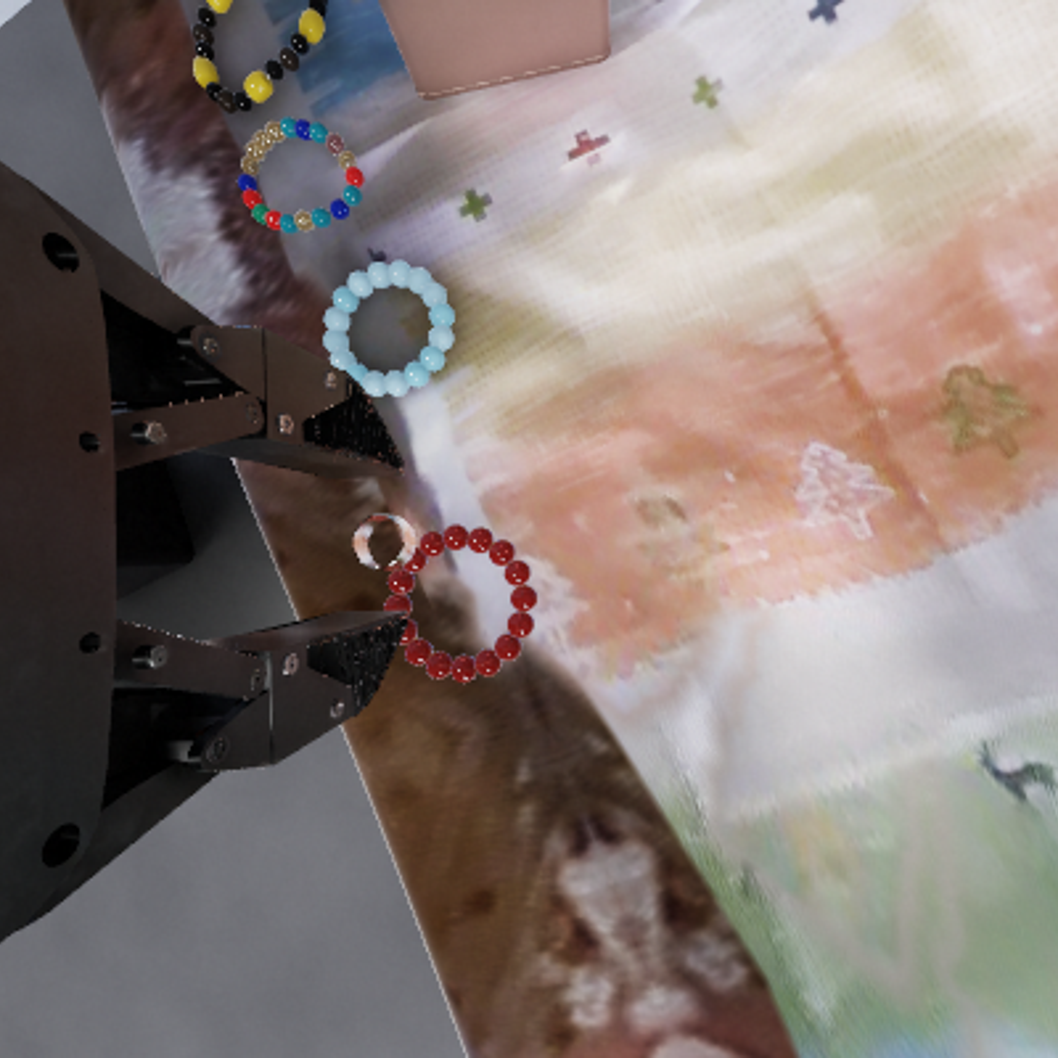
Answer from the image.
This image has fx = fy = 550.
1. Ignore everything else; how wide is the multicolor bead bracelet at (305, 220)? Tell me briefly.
2.4 inches
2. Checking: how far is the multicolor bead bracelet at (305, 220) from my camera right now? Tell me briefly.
Estimated at 11.1 inches.
